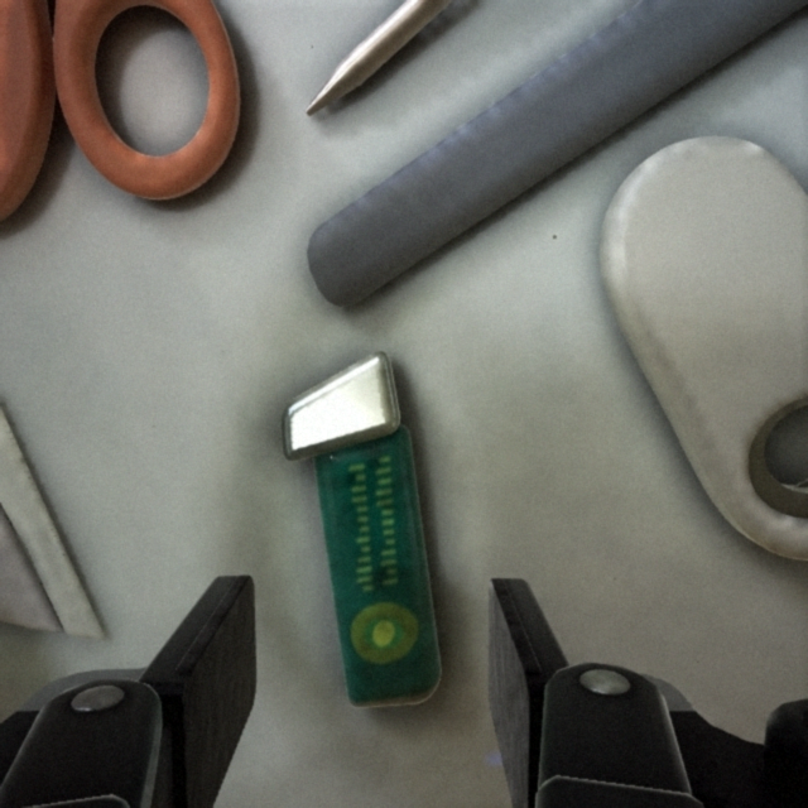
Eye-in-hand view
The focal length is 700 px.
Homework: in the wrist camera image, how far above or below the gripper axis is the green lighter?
0.3 cm up

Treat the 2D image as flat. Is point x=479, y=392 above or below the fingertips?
Above

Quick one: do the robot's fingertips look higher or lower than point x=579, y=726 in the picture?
Higher

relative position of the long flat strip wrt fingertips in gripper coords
9.2 cm left, 1.5 cm up and 6.0 cm forward

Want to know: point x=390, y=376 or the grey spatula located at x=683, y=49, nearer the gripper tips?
Point x=390, y=376

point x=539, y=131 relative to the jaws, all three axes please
3.6 cm right, 9.7 cm up and 5.5 cm forward

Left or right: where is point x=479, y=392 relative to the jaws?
Right

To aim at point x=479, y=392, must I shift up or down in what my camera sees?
Up

